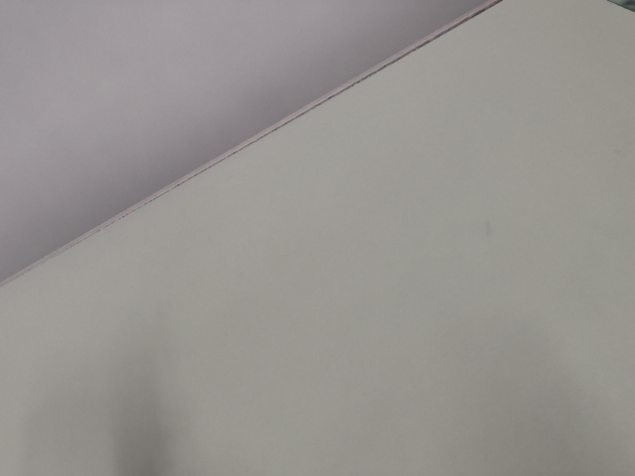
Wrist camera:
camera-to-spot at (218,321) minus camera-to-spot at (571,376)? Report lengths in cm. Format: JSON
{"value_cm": 11.3}
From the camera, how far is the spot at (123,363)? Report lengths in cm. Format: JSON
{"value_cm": 36.7}
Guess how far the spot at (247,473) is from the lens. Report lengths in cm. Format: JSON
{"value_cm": 27.7}
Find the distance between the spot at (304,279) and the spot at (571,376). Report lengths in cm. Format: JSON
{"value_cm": 14.4}
